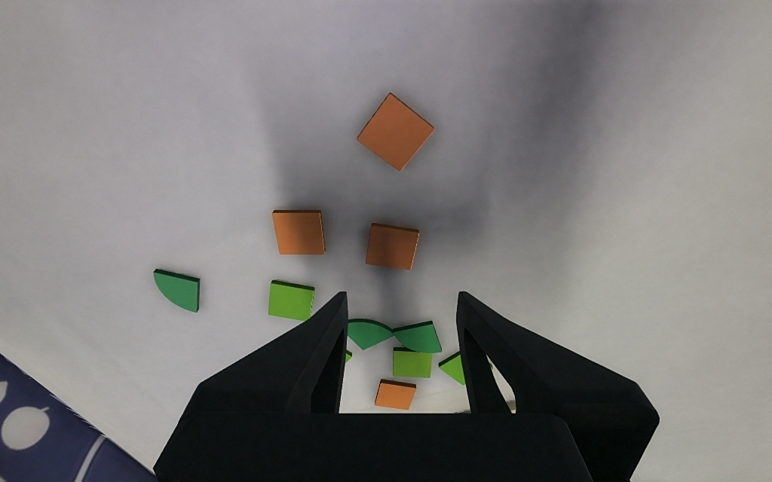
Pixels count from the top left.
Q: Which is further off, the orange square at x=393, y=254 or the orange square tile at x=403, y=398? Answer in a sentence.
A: The orange square tile is the more distant one.
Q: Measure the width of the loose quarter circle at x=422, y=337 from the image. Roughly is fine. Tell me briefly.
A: 2 centimetres or so.
